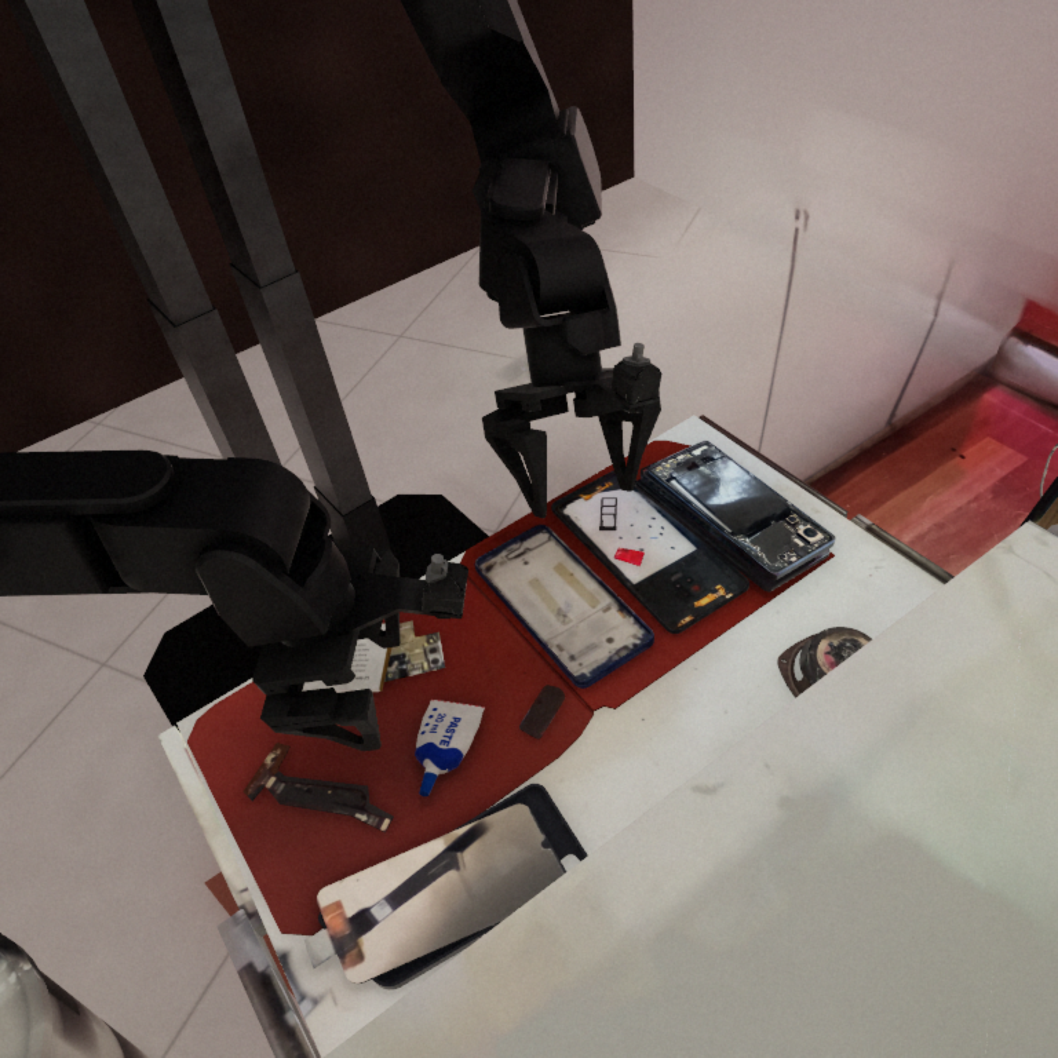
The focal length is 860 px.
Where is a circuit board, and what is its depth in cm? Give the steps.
Pixel: (419, 652)
Edges: (391, 652), (440, 641)
Span in the image = sqrt((440 - 391)^2 + (652 - 641)^2) = 50 px
Physical span: about 4.0 cm
Depth = focal length * physical span / span in the image = 860 * 4.0 / 50 = 68.8 cm
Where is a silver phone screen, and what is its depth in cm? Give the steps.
Pixel: (372, 940)
Edges: (307, 951), (550, 843)
Span in the image = sqrt((550 - 307)^2 + (951 - 843)^2) = 266 px
Physical span: about 16.6 cm
Depth = focal length * physical span / span in the image = 860 * 16.6 / 266 = 53.7 cm
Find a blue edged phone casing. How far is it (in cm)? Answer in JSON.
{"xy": [535, 590], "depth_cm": 72.3}
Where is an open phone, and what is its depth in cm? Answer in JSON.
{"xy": [791, 537], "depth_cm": 71.9}
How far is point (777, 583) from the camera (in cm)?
69.4
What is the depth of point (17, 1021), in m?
0.905
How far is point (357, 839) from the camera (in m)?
0.593
